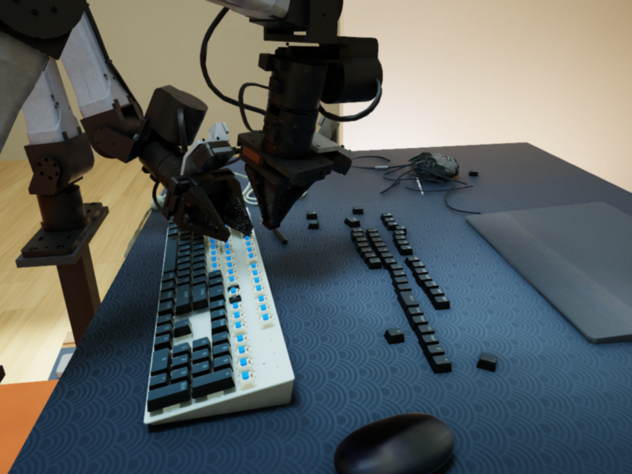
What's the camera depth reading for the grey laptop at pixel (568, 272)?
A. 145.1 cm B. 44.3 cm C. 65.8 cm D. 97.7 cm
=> C
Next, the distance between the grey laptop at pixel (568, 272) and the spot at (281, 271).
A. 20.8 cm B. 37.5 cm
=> B
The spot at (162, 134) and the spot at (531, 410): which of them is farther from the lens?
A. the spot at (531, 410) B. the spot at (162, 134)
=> B
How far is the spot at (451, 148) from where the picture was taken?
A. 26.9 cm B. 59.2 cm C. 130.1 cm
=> C
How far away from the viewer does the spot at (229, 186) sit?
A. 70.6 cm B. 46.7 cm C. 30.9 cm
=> A
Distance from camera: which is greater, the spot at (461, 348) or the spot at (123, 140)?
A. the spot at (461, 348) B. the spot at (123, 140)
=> B
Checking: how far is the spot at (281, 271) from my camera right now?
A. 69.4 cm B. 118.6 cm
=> A
